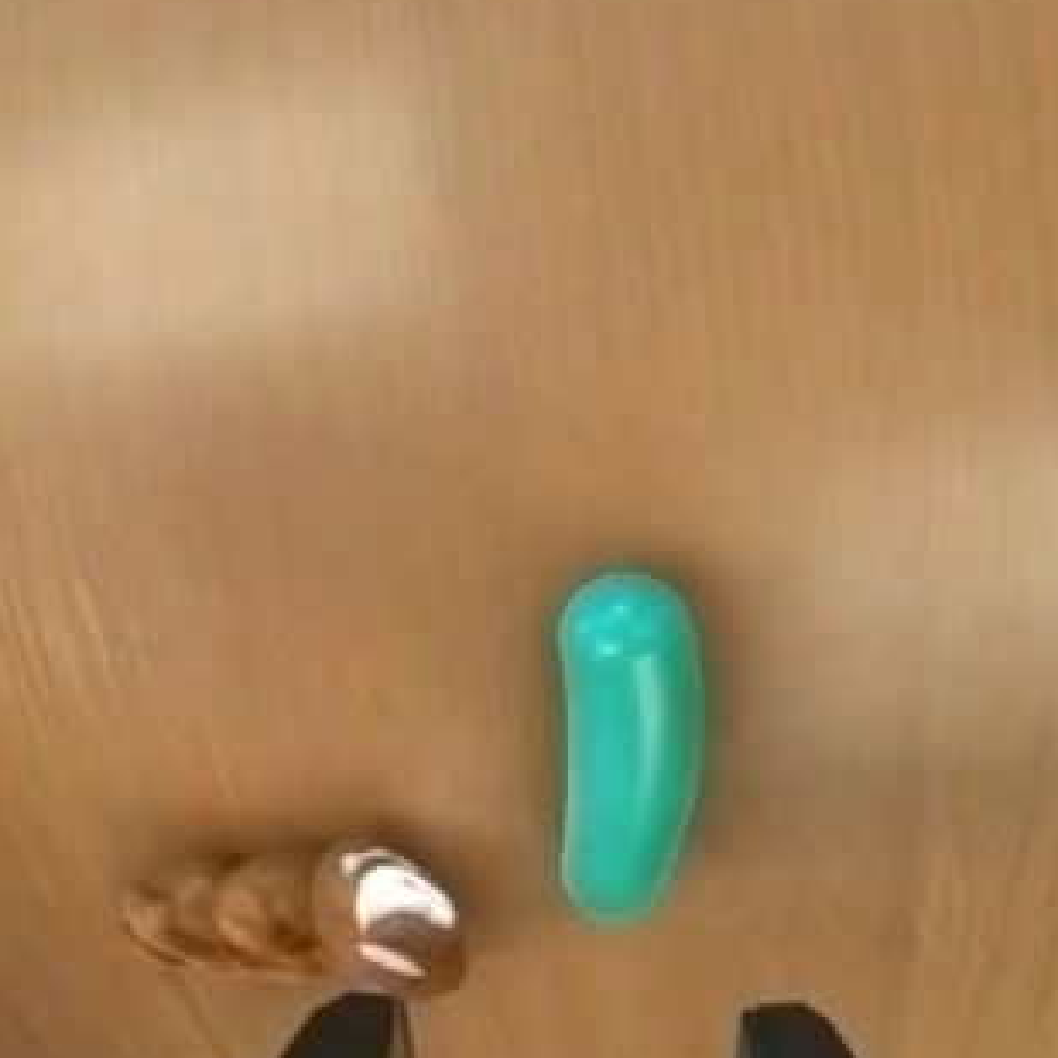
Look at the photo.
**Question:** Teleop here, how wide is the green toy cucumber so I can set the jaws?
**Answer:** 2.3 centimeters

